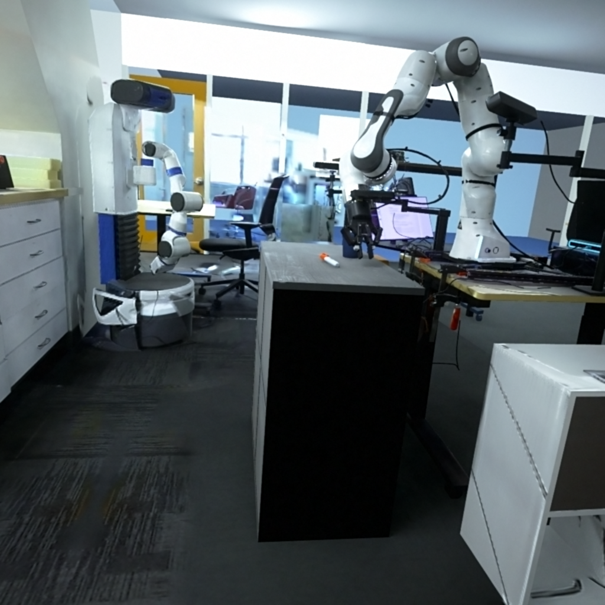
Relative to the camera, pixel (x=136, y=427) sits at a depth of 187 cm.
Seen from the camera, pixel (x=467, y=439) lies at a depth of 196 cm.
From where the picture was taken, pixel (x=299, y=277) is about 120 cm away.
